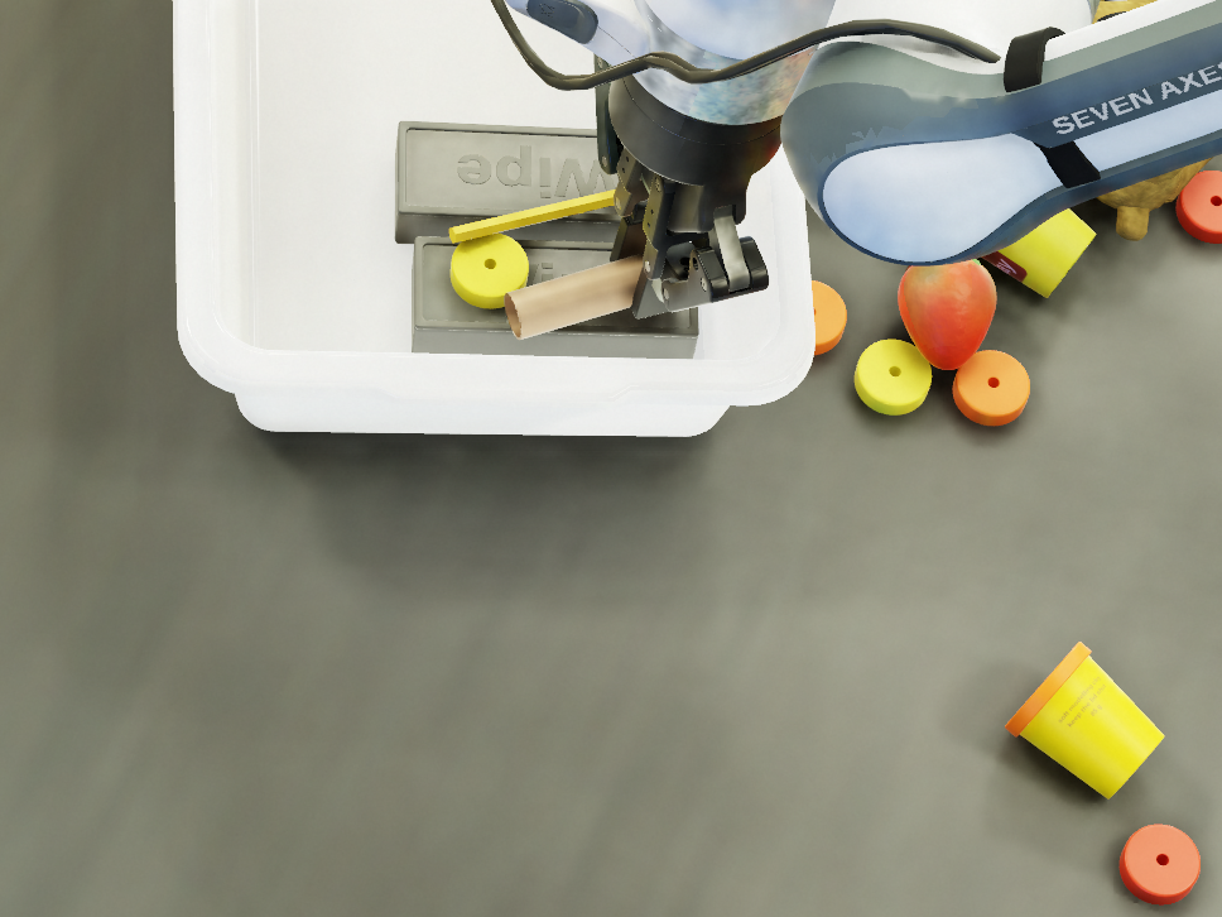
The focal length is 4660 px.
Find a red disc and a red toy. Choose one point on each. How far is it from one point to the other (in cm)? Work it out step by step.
Red disc: pixel (1162, 865), depth: about 199.8 cm
Red toy: pixel (946, 312), depth: about 207.0 cm
Gap across the image: about 25.8 cm
Depth gap = 207.0 - 199.8 = 7.2 cm
Distance = sqrt(gap across the image^2 + depth gap^2) = sqrt(25.8^2 + 7.2^2) = 26.8 cm
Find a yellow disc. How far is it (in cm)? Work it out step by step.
Position in the image: (895, 371)
Edge pixels: (857, 365), (928, 389)
Apparent size = sqrt((928 - 857)^2 + (389 - 365)^2) = 75 px
Actual size: about 3.4 cm
Depth = focal length * actual size / apparent size = 4660 * 3.4 / 75 = 211.3 cm
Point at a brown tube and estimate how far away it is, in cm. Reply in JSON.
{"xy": [586, 305], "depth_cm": 201.9}
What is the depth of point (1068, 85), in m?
1.683
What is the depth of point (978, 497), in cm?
207.7
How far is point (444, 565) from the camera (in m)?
2.024
